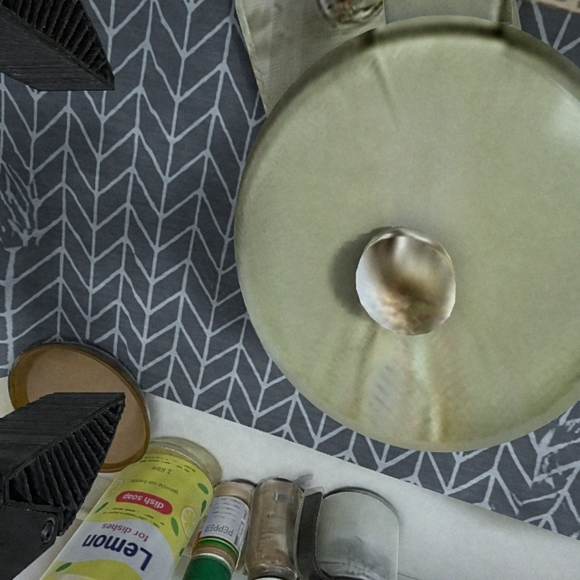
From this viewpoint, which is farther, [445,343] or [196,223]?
[196,223]

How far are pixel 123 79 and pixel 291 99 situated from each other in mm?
261

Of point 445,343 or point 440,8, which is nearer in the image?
point 440,8

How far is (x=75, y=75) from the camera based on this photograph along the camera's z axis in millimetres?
158

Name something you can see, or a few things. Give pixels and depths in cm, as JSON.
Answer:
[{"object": "green capped spice bottle", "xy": [223, 529], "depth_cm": 46.7}]

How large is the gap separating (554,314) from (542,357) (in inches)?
0.57

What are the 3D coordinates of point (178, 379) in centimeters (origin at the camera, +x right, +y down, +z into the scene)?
(-9.8, 7.8, 47.9)

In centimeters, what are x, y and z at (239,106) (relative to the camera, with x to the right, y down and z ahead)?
(-3.4, -12.4, 37.1)

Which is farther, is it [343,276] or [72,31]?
[343,276]

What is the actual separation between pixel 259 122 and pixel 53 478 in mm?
287

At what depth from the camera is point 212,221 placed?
0.412 metres

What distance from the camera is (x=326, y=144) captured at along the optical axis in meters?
0.165

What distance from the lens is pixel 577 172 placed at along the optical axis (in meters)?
0.151

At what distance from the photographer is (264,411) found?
470 mm

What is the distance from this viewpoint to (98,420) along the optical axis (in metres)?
0.164

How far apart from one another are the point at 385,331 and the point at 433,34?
89mm

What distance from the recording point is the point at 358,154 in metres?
0.163

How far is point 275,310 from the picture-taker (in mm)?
189
